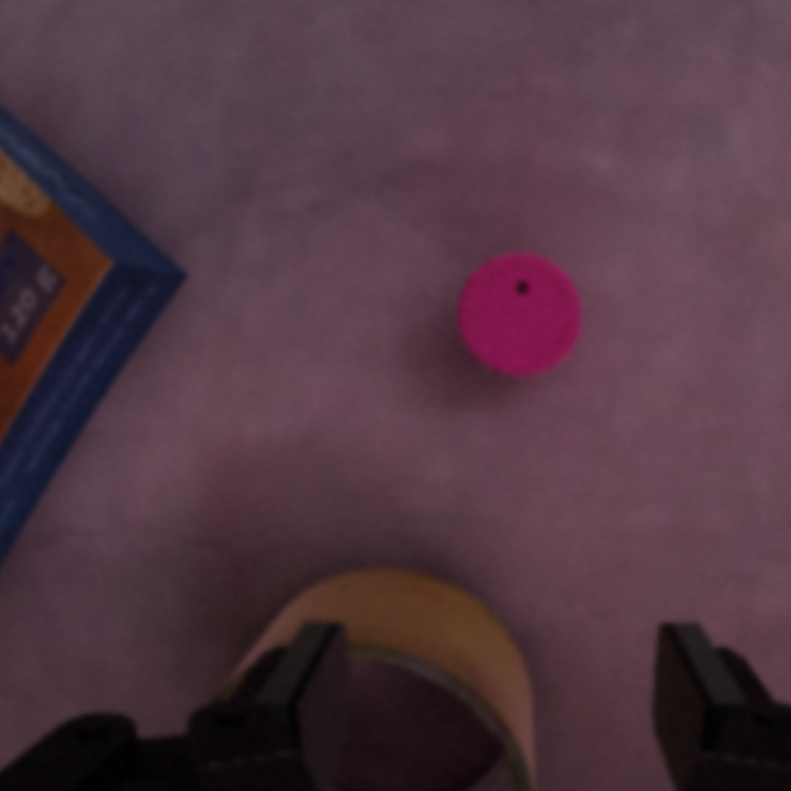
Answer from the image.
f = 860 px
the pink cup width (real): 27 millimeters
camera depth of the pink cup: 183 millimeters
